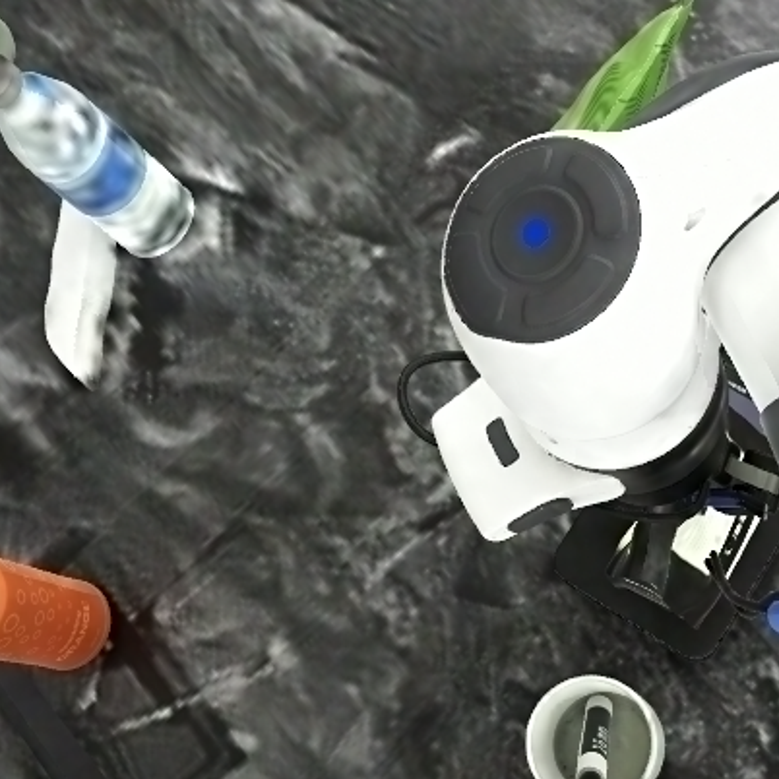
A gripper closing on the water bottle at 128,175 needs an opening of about 0.066 metres.
